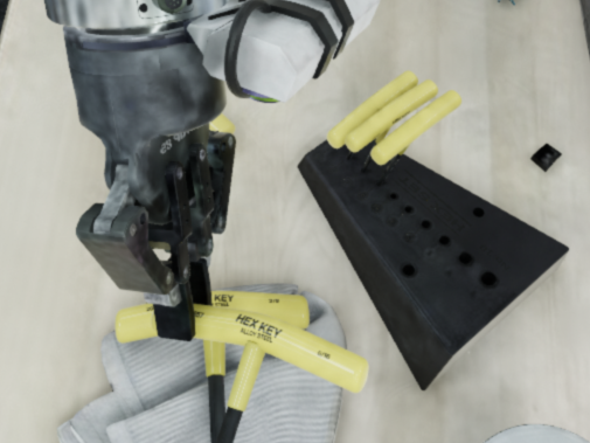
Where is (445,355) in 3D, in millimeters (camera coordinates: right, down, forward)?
(103, 91, 608)

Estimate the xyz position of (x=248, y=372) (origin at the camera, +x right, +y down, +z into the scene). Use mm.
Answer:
(-25, 82, 489)

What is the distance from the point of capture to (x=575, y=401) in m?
0.65

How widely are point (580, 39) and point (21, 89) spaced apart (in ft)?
1.59

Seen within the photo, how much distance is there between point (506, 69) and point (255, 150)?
23.9cm

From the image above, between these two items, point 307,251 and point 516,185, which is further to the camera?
point 516,185

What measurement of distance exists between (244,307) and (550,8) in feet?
1.40

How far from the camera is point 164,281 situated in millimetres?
457

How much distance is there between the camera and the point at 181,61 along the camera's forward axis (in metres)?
0.42

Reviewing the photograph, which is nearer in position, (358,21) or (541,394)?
(358,21)

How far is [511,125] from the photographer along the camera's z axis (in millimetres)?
753

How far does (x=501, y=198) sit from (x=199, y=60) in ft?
1.21

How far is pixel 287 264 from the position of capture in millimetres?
669

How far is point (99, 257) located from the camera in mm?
440

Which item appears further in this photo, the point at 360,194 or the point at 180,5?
the point at 360,194

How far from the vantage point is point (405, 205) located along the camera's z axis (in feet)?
2.20

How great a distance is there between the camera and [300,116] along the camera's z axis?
0.73 metres
